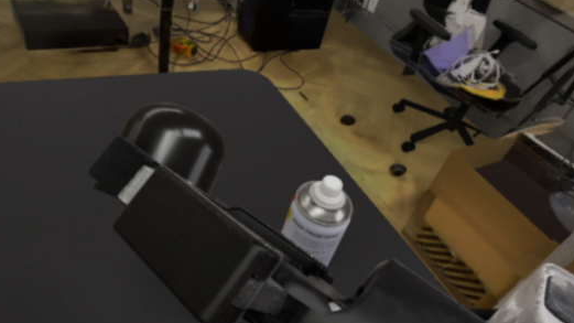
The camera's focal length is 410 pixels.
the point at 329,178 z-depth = 12.9 inches
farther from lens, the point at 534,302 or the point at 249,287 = The point at 534,302
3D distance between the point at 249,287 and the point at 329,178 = 8.6 inches
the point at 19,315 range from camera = 14.1 inches
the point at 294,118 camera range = 26.7 inches
